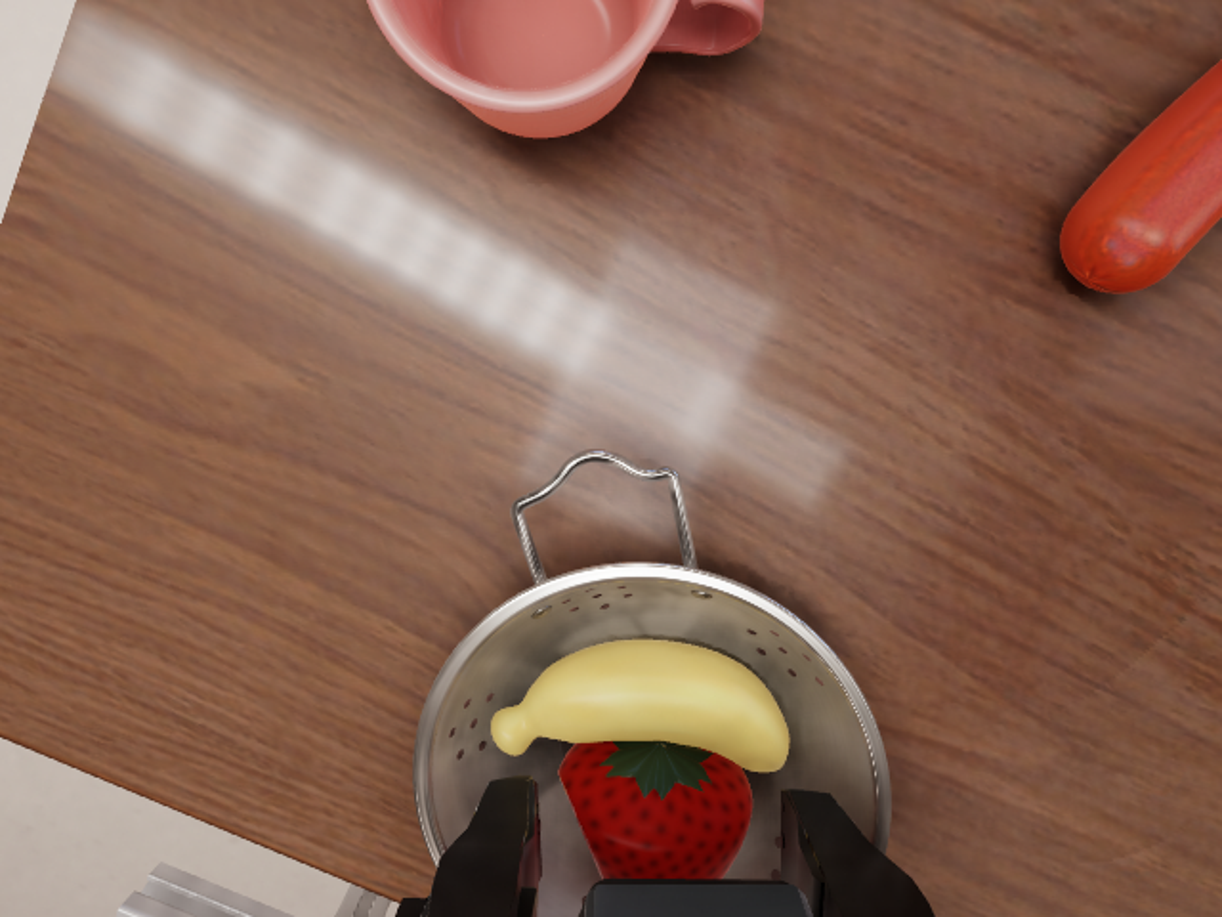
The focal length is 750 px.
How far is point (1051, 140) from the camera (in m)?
0.18
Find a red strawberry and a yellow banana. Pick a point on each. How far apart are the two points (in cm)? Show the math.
Red strawberry: at (678, 830), depth ≈ 15.5 cm
Yellow banana: at (604, 692), depth ≈ 16.9 cm
Gap in the image plane ≈ 2.9 cm
Depth gap = 16.9 - 15.5 = 1.4 cm
Straight-line distance = √(gap in the image plane² + depth gap²) = √(2.9² + 1.4²) = 3.2 cm
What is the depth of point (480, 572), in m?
0.19
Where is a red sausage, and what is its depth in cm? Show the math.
Pixel: (1116, 220)
Opposite edges: (1126, 147), (1208, 229)
Size in the image = √((1208 - 1126)² + (229 - 147)²) = 116 px
Physical size ≈ 2.5 cm
Depth = focal length · physical size / size in the image = 750 · 2.5 / 116 = 16.2 cm
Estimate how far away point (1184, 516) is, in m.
0.19
